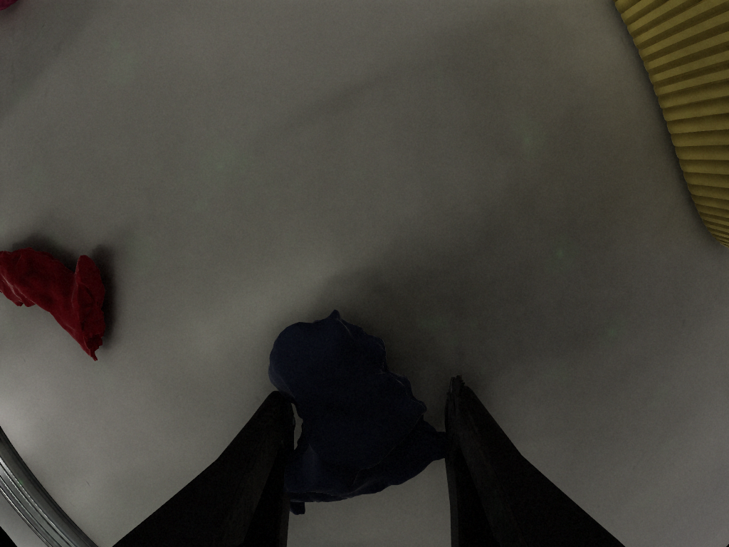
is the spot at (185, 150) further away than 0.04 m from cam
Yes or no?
Yes
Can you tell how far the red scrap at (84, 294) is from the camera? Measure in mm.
About 95 mm
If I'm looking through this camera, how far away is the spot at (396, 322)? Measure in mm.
About 107 mm
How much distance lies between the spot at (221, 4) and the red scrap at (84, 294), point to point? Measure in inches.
About 4.4 in
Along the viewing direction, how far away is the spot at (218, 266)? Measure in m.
About 0.104 m
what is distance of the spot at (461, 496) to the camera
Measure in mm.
About 78 mm
